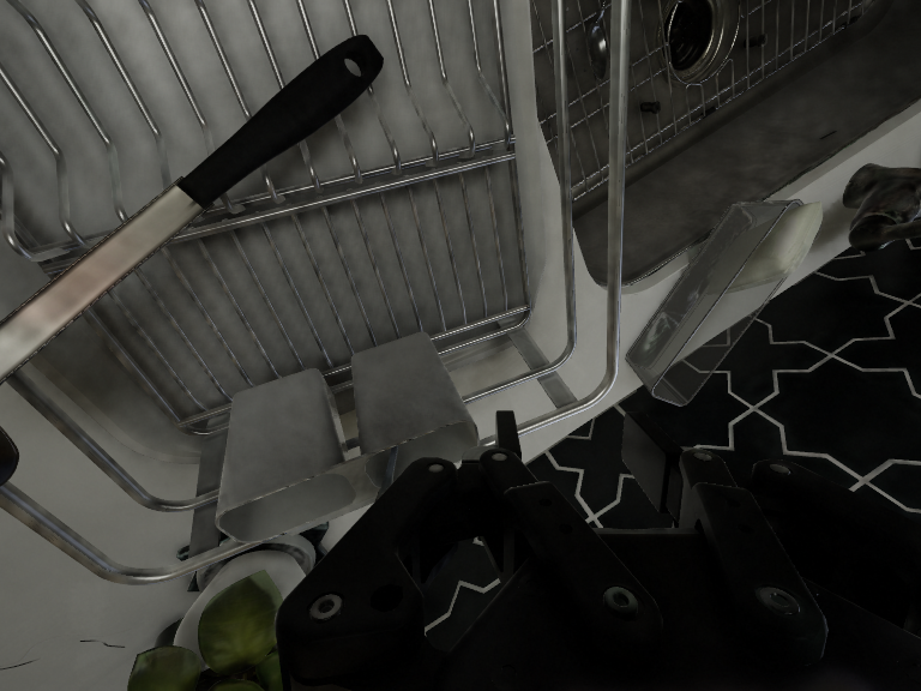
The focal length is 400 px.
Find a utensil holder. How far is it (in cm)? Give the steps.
Pixel: (293, 464)
Opposite edges: (222, 478), (461, 398)
Size in pixels = sqrt((461 - 222)^2 + (478 - 398)^2) = 252 px
Real size ≈ 14.5 cm
Depth = focal length * real size / size in pixels = 400 * 14.5 / 252 = 23.0 cm
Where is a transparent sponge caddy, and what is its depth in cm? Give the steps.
Pixel: (711, 320)
Opposite edges: (685, 270), (755, 318)
Size in pixels = sqrt((755 - 685)^2 + (318 - 270)^2) = 85 px
Real size ≈ 8.8 cm
Depth = focal length * real size / size in pixels = 400 * 8.8 / 85 = 41.4 cm
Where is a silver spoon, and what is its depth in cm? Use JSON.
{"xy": [593, 46], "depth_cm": 50.1}
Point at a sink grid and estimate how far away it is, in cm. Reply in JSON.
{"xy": [748, 42], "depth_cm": 58.9}
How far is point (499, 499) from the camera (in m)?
0.100
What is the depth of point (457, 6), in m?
0.254
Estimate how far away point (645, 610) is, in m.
0.061
